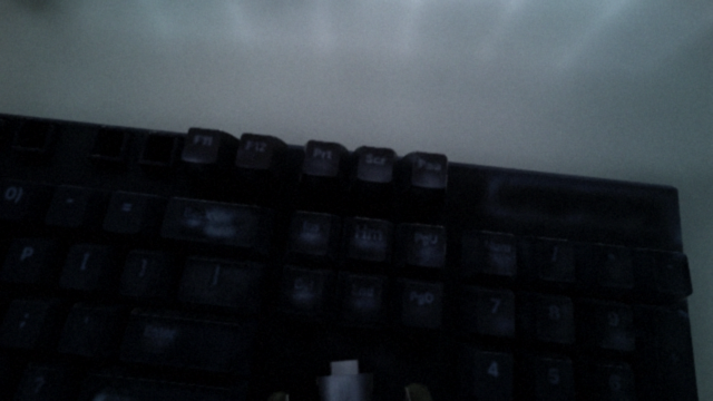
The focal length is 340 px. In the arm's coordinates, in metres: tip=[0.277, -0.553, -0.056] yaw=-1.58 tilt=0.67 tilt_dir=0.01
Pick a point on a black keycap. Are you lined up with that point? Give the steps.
Black keycap: pixel (212, 149)
Where the gripper would land if lowered vertically: (348, 391)
Error right in the image ~ -0.046 m
Error up in the image ~ 0.079 m
Image right, in the arm's axes = (cos(yaw), sin(yaw)) = (cos(-1.58), sin(-1.58)) = (-0.009, -1.000)
Image up, in the arm's axes = (-sin(yaw), cos(yaw)) = (1.000, -0.009)
Move = error right * image right + error up * image up = -0.046 * (-0.009, -1.000) + 0.079 * (1.000, -0.009) = (0.079, 0.045) m
Goal = tip + move = (0.277, -0.553) + (0.079, 0.045) = (0.356, -0.508) m
Length of the move = sqrt(0.079**2 + 0.045**2) = 0.091 m
Lined up (within 0.02 m)? 0.091 >= 0.02, so no
